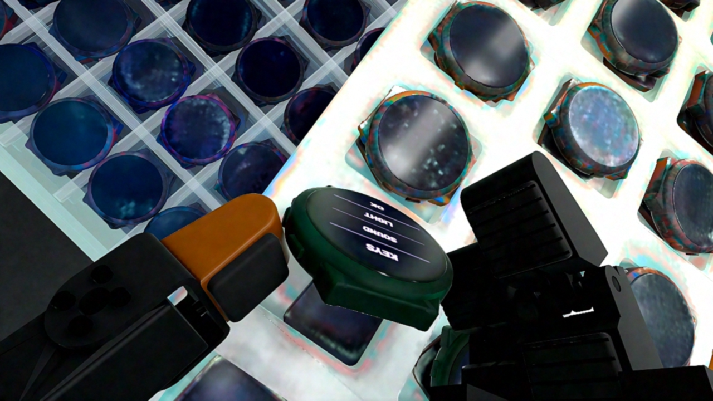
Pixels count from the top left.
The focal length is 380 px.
Question: Depth reading at the black watch located at (x=419, y=163)?
Answer: 17.8 centimetres

Question: need distance the black watch located at (x=419, y=163) to pixel (x=413, y=97)
Answer: 3.3 centimetres

Question: From the camera's point of view, is pixel (x=61, y=318) or pixel (x=223, y=142) farther away?
Answer: pixel (x=223, y=142)

Question: What's the camera depth reading for pixel (x=413, y=97)?
Answer: 18.3 centimetres

